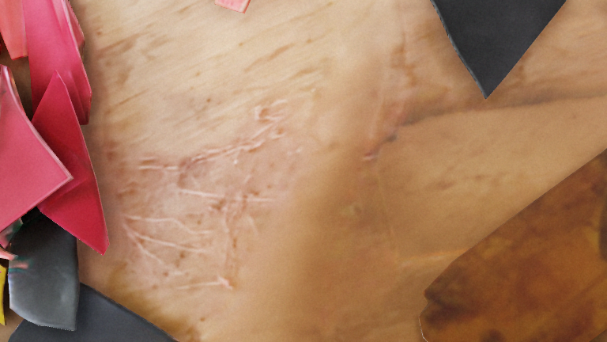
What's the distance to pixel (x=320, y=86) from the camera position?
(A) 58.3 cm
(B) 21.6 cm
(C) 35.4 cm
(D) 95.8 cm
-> B
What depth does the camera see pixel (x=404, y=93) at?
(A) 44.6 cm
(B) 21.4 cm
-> B
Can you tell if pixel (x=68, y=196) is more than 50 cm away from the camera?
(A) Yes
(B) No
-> B
